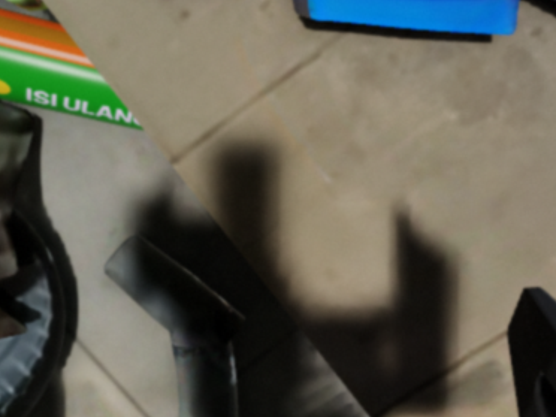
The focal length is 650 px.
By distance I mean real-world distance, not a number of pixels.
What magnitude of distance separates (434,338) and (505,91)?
10.1 centimetres

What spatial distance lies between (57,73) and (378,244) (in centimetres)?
23.2

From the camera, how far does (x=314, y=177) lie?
0.258 metres

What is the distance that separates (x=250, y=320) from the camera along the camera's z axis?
1.619 ft

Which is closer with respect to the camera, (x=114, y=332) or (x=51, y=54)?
(x=51, y=54)

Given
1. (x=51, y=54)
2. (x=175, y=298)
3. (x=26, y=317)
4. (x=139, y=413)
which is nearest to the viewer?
(x=51, y=54)

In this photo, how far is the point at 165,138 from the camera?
0.260 m

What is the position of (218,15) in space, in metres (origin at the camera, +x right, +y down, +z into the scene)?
(-0.023, -0.074, 0.250)

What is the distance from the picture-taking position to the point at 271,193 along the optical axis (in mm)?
260

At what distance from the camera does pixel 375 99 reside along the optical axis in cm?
25.0

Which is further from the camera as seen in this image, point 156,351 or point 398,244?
point 156,351

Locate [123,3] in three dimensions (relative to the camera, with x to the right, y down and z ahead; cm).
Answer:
(-5.9, -7.9, 25.3)

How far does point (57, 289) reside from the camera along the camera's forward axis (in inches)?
17.53

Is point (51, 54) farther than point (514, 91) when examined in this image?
Yes

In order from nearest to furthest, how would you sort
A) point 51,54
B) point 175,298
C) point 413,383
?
point 413,383 < point 51,54 < point 175,298

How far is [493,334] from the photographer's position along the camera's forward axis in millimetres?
262

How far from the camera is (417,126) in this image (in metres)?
0.251

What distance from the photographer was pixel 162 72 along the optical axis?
25.6 centimetres

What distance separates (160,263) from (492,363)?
0.847 ft

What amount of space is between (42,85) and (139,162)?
10.6cm

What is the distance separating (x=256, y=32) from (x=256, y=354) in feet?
1.003

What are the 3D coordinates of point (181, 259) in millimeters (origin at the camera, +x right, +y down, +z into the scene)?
(-72, 38, 490)

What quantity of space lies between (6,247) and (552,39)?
0.313 m
